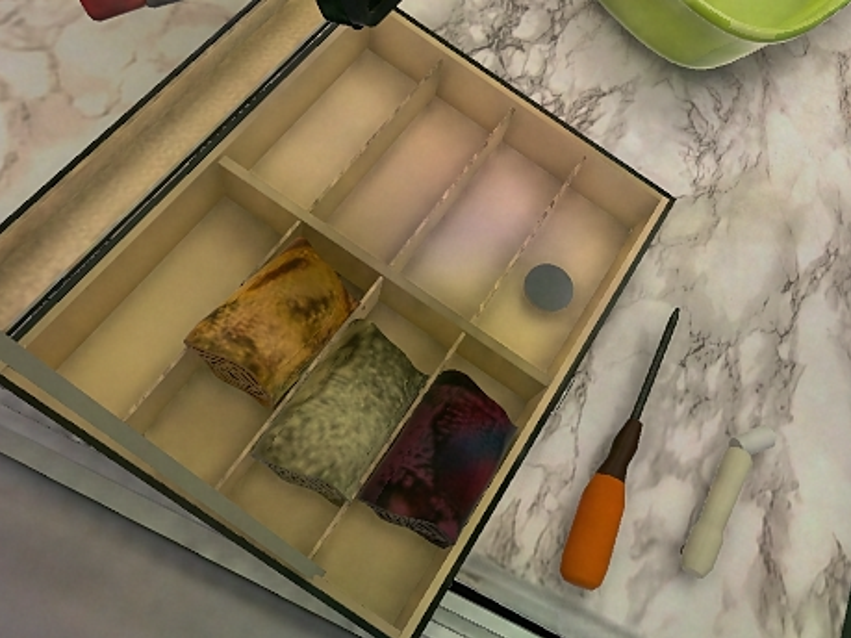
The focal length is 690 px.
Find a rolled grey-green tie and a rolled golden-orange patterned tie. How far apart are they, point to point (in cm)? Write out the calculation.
Rolled grey-green tie: at (379, 392), depth ≈ 35.8 cm
Rolled golden-orange patterned tie: at (269, 351), depth ≈ 35.0 cm
Difference across the image ≈ 5.8 cm
Depth difference = 35.8 - 35.0 = 0.8 cm
Total distance = √(difference across the image² + depth difference²) = √(5.8² + 0.8²) = 5.9 cm
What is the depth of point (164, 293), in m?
0.409
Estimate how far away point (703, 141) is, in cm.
55.3
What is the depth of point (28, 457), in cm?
42.0
